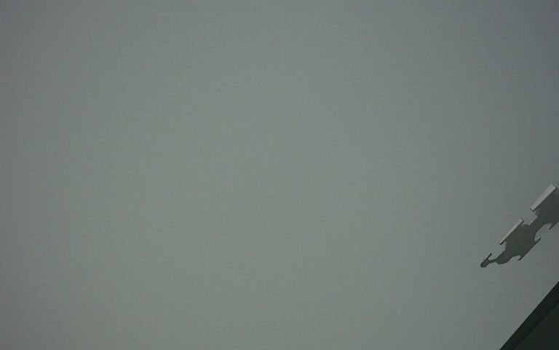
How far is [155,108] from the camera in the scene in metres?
0.867

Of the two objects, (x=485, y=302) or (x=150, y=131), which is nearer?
(x=150, y=131)

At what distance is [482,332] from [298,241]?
0.198 metres

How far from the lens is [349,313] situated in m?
1.034

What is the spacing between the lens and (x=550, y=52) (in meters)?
1.011

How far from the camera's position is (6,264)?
87.1 centimetres

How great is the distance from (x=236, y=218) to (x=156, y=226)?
5.2 centimetres

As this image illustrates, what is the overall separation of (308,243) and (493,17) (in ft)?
0.561

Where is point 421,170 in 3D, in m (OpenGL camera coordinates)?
(0.085, 0.002, -1.003)

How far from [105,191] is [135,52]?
3.25 inches

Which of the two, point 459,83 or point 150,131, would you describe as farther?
point 459,83

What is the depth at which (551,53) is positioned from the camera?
101.2cm

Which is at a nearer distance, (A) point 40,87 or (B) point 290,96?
(A) point 40,87

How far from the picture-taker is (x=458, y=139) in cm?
100.7

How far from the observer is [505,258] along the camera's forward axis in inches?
42.91

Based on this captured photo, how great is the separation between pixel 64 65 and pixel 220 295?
204 mm

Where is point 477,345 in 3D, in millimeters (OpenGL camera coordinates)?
(134, -115, -1120)

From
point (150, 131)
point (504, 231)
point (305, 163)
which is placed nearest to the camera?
point (150, 131)

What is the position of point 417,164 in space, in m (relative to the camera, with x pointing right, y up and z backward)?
(0.083, 0.006, -0.998)

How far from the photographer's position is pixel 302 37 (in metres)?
0.896

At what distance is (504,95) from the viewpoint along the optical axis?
100.9cm

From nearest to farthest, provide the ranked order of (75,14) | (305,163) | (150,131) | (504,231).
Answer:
(75,14), (150,131), (305,163), (504,231)
